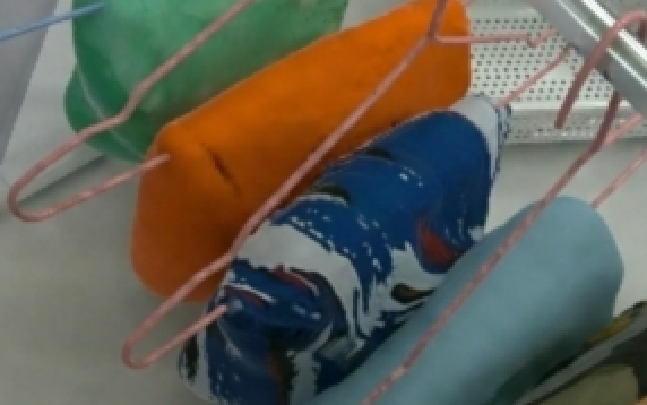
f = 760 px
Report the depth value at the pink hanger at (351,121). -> ~39.0 centimeters
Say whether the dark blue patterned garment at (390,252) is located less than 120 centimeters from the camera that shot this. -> yep
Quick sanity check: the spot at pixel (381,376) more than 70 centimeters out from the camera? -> nope
